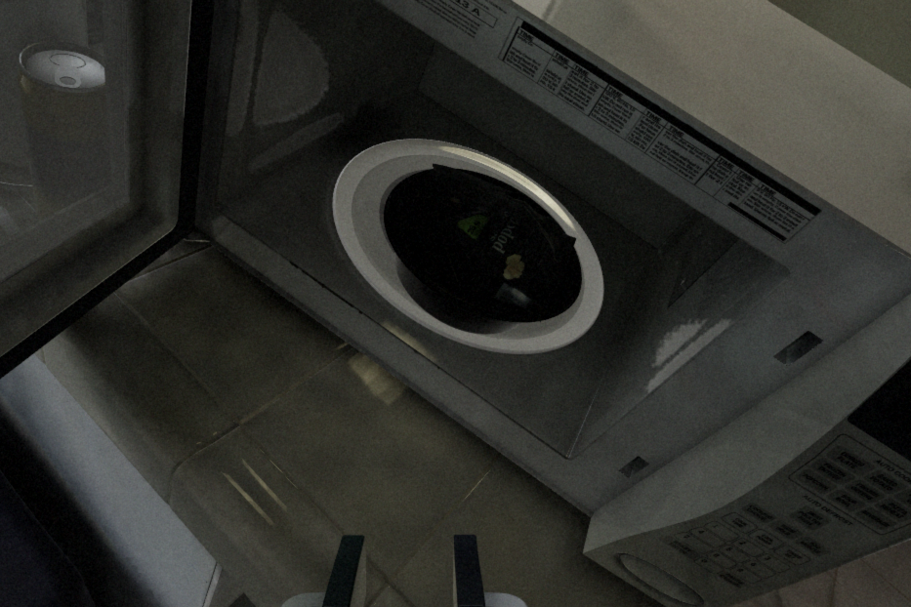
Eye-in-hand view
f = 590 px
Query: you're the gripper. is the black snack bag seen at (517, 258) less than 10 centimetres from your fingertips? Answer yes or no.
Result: no
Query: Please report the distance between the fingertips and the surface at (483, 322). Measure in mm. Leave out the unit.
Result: 296
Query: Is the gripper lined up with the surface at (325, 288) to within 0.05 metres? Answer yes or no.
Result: no
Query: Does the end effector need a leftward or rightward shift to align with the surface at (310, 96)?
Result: left
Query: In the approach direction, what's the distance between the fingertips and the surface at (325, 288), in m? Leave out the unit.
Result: 0.296
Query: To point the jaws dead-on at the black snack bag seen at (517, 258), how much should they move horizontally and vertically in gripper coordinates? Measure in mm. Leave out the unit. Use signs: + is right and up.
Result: [72, 74]
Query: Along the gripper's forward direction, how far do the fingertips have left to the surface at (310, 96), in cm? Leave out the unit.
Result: 37.0
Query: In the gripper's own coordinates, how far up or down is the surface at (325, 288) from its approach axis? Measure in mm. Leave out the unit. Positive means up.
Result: 49
